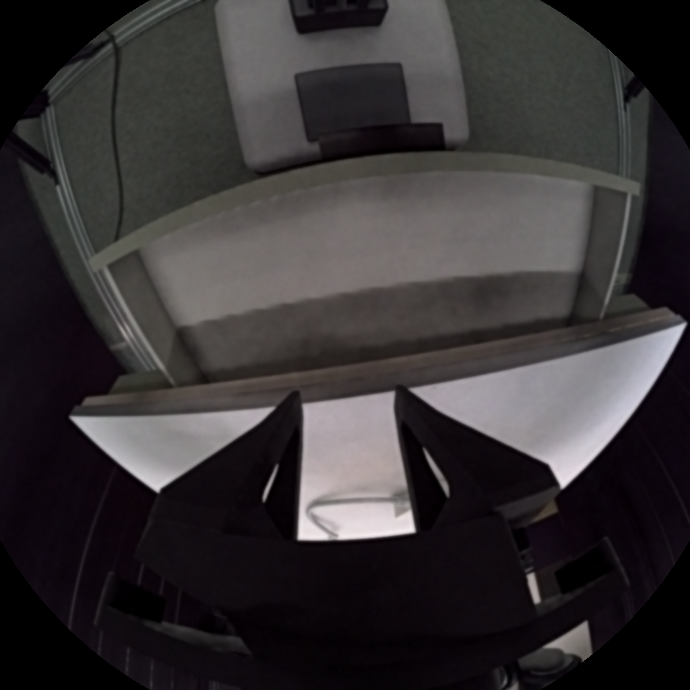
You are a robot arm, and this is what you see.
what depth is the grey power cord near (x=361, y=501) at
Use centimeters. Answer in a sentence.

The grey power cord near (x=361, y=501) appears at a camera distance of 26.6 centimeters.

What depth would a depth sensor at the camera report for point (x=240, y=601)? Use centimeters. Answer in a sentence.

Seen from the camera, point (x=240, y=601) lies at a depth of 2.8 centimeters.

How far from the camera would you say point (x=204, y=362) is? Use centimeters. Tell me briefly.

The picture puts point (x=204, y=362) at a depth of 26.7 centimeters.

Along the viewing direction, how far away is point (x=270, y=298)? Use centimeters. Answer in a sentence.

Relative to the camera, point (x=270, y=298) sits at a depth of 22.5 centimeters.

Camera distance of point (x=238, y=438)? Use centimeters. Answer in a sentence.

The estimated depth of point (x=238, y=438) from the camera is 6.9 centimeters.

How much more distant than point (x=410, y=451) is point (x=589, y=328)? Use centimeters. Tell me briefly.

Relative to point (x=410, y=451), point (x=589, y=328) is further back by 8.4 centimeters.

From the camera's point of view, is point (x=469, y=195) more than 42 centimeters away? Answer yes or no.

No.

